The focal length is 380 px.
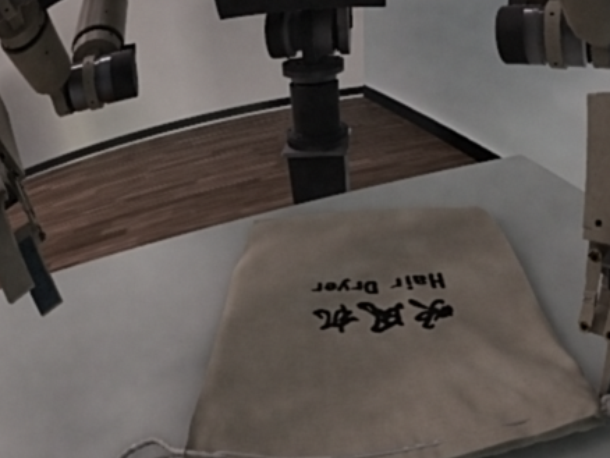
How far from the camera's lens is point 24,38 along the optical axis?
311 millimetres

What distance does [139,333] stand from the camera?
1.018ft

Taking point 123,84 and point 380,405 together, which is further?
point 123,84

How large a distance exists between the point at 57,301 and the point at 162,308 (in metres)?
0.12

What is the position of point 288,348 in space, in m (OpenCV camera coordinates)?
(-0.014, 0.085, 0.262)

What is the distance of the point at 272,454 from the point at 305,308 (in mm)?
124

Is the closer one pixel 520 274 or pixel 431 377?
pixel 431 377

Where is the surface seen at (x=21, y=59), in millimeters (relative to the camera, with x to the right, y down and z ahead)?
(-353, -190, 335)

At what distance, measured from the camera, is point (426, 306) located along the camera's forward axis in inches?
10.87

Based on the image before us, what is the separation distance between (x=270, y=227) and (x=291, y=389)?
0.20m

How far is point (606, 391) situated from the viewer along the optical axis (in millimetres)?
159

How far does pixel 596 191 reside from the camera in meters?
0.15

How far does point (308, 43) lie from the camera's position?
0.64 m

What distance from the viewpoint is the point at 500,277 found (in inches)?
11.17

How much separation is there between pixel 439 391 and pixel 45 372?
336 millimetres

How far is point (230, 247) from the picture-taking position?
39.8 centimetres

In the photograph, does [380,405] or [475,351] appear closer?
[380,405]
